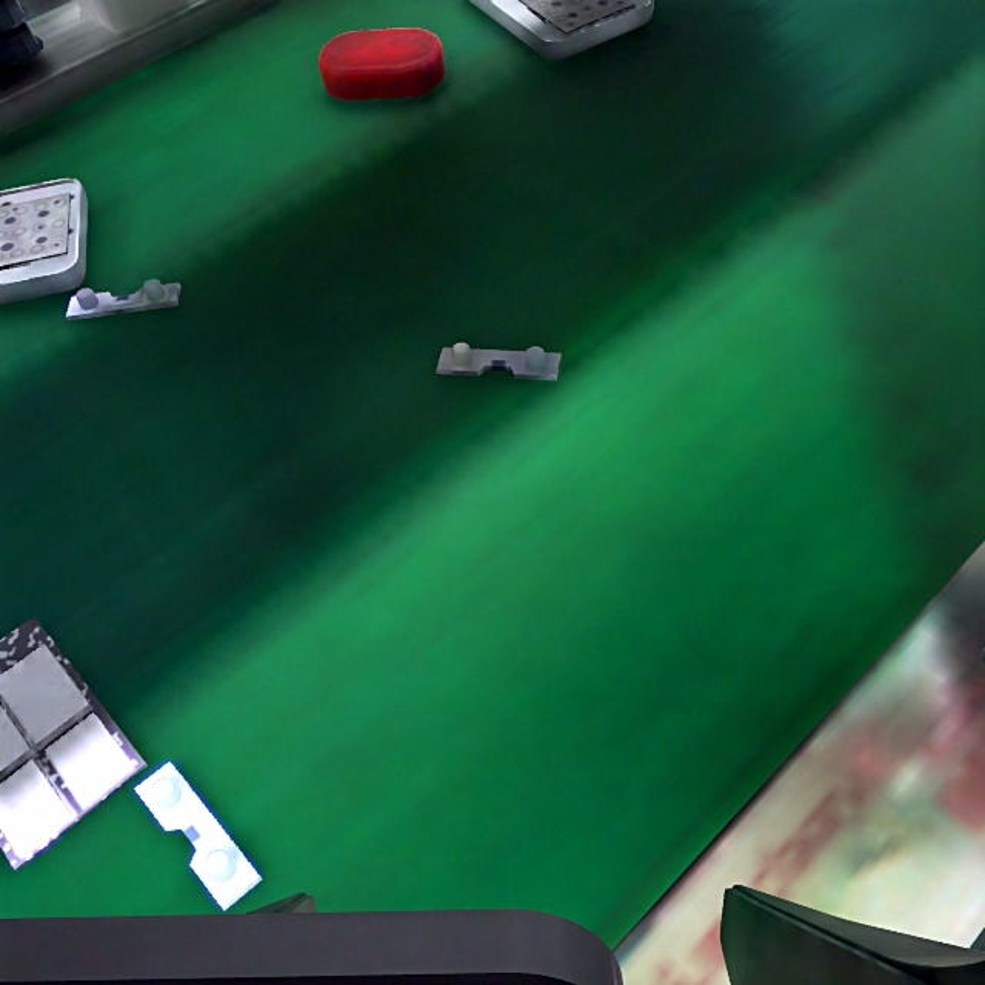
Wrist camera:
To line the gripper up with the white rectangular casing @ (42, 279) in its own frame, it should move 171 millimetres left and 34 millimetres up.
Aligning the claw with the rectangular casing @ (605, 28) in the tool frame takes 46 millimetres right and 115 millimetres up.
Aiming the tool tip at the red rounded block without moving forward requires 52 millimetres left and 97 millimetres up.
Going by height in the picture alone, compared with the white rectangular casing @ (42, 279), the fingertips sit lower.
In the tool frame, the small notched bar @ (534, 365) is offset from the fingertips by 10 millimetres right, 19 millimetres up and 202 millimetres forward.
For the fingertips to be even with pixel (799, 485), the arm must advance 157 millimetres.
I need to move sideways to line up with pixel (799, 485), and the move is 88 millimetres right.
